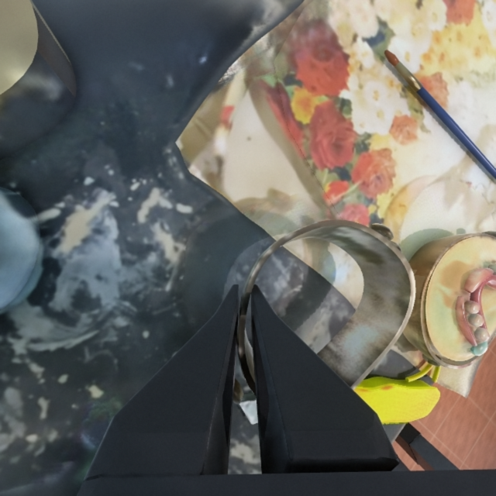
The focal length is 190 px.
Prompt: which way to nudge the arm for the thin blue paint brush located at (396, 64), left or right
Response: Right.

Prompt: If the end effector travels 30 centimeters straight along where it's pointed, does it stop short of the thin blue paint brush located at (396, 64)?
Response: No.

